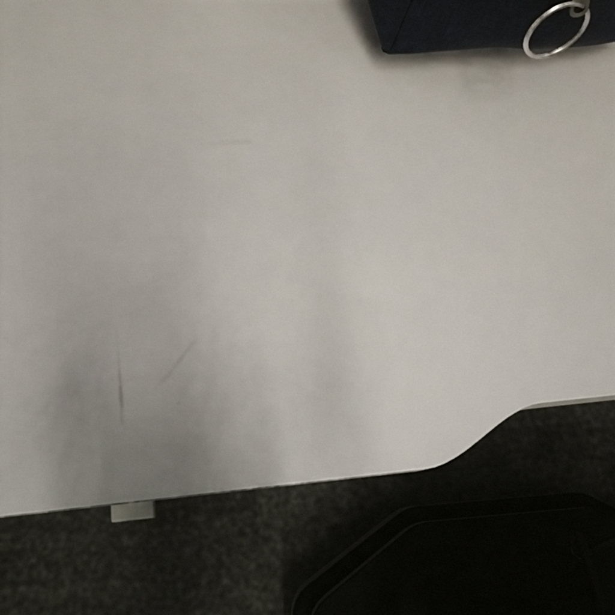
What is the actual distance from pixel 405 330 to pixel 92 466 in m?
0.158

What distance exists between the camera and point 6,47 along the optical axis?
377 mm

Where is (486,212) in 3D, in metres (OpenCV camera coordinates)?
(0.092, -0.049, 0.363)

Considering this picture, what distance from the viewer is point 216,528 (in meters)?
0.979

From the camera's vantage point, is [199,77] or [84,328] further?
[199,77]

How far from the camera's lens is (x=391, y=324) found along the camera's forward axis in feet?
1.127

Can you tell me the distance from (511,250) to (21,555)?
0.857 m

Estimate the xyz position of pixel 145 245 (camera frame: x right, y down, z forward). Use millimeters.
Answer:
(-80, -30, 349)

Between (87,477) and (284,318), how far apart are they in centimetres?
11.5

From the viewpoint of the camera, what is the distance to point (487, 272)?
353mm

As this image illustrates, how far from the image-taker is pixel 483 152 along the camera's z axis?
1.221ft

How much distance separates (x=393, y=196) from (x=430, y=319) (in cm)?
6.7

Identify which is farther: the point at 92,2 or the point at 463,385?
the point at 92,2

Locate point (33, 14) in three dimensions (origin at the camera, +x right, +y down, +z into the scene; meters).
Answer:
(-0.149, -0.159, 0.383)

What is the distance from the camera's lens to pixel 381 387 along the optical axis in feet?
1.098

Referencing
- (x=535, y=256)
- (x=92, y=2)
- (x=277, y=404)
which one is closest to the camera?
(x=277, y=404)

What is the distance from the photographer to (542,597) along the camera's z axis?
0.831 meters

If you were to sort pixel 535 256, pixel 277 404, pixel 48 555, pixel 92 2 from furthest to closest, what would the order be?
pixel 48 555, pixel 92 2, pixel 535 256, pixel 277 404

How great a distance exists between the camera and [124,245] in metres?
0.349

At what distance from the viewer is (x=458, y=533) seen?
33.35 inches

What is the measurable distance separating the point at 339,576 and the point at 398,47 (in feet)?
2.256

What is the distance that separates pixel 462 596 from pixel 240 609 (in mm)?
306

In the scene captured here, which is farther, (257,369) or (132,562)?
(132,562)
